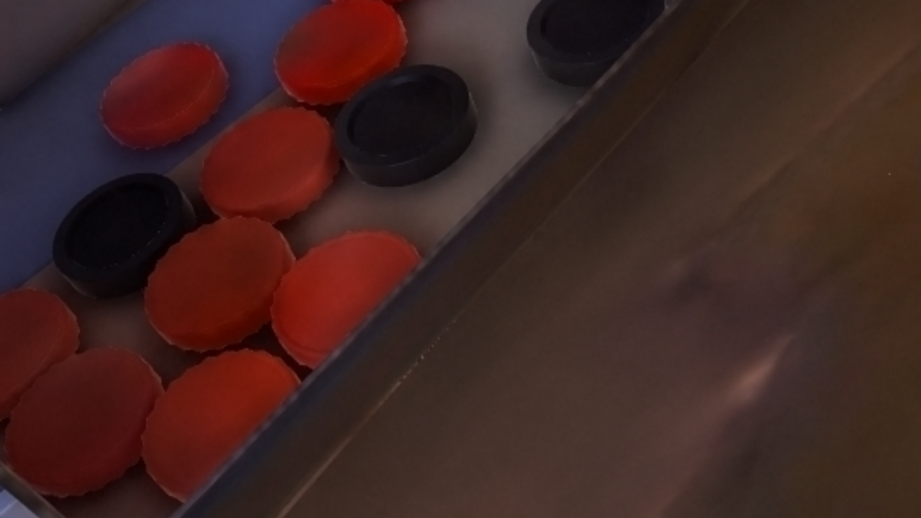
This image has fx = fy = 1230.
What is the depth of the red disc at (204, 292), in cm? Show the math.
Actual size ≈ 3.2 cm
Endpoints: (153, 324), (286, 244)
Size in the image = sqrt((286 - 153)^2 + (324 - 244)^2) = 155 px
Distance = focal length * actual size / size in the image = 1230 * 3.2 / 155 = 25.4 cm
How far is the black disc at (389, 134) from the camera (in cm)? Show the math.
Actual size ≈ 3.1 cm
Endpoints: (343, 157), (470, 94)
Size in the image = sqrt((470 - 343)^2 + (157 - 94)^2) = 142 px
Distance = focal length * actual size / size in the image = 1230 * 3.1 / 142 = 26.9 cm
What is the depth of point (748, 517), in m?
0.41
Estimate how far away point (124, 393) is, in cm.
24.5
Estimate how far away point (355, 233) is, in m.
0.25
